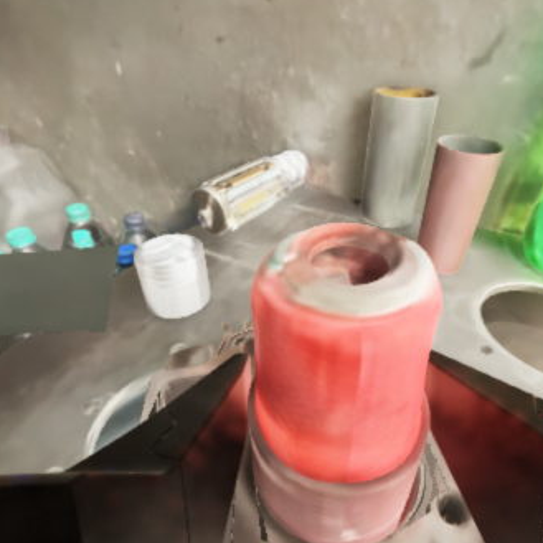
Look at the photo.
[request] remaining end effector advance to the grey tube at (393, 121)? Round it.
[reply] 23 cm
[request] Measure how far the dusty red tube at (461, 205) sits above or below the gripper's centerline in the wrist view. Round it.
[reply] up: 3 cm
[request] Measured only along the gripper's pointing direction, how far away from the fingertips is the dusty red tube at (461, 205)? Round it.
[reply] 17 cm
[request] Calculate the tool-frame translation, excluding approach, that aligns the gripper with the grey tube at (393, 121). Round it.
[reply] right: 8 cm and up: 9 cm
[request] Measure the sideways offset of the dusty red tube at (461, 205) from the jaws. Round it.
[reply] right: 11 cm
